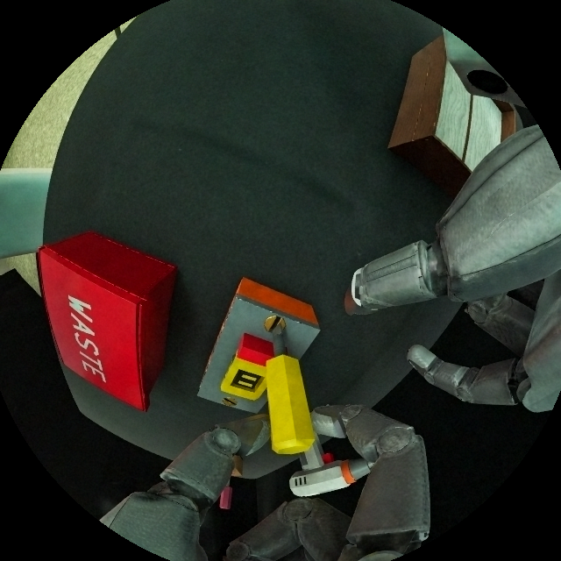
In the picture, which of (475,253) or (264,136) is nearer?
(475,253)

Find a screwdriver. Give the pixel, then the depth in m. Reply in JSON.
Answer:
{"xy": [280, 387], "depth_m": 0.100}

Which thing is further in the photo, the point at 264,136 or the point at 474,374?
the point at 264,136

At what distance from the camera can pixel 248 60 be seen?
11.0cm

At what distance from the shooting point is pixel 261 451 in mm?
349

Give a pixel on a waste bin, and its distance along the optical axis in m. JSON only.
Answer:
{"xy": [117, 260], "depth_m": 0.142}

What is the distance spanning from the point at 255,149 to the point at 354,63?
5.59 inches

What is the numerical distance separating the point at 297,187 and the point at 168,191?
0.115m

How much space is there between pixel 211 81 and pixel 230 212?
0.131 meters

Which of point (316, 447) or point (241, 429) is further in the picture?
point (316, 447)

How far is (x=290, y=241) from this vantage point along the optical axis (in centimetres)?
18.1

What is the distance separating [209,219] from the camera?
16.9 cm

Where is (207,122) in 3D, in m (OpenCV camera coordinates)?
(-0.063, -0.137, 0.135)

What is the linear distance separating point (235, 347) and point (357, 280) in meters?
0.121

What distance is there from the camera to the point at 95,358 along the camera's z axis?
0.133 m

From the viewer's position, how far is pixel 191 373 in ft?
0.786

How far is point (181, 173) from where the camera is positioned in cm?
15.1

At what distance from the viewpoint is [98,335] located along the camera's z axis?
0.123 m

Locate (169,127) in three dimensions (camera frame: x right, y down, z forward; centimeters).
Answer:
(-10.0, -13.8, 13.2)

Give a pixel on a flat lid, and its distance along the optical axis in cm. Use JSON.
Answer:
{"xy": [95, 337], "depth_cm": 12.4}
